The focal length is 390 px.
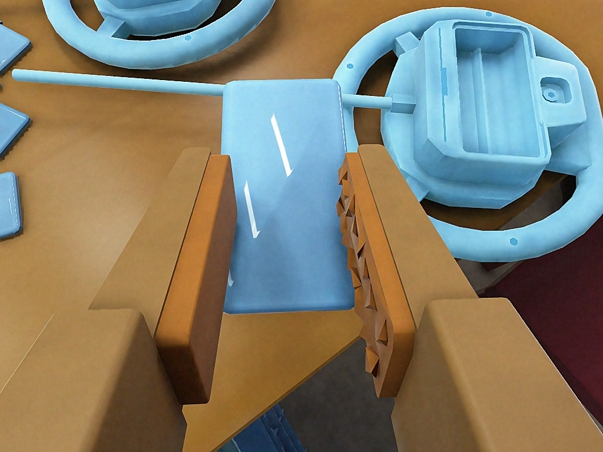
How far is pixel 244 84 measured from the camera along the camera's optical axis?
0.265 feet

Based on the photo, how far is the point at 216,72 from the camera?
0.158 m

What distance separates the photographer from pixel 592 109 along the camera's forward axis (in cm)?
13.7

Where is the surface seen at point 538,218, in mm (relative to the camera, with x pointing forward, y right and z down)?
(959, 590, -18)

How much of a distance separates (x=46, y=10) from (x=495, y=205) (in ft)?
0.619

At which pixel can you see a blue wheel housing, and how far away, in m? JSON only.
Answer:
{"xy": [502, 132], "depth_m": 0.130}

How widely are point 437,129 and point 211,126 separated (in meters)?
0.083

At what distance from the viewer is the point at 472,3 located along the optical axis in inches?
6.82

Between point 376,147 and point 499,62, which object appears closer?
point 376,147

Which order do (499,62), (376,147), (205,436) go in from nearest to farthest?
(376,147) < (205,436) < (499,62)

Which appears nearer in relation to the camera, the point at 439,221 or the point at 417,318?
the point at 417,318

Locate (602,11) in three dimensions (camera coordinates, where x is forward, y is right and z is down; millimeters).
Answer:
(173, 135, -96)

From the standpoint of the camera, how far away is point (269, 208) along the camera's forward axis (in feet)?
0.233

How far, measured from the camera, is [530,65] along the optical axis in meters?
0.127

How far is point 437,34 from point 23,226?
0.157m

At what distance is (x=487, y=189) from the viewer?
125 mm

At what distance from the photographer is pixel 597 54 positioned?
0.164 m

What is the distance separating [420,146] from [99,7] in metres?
0.136
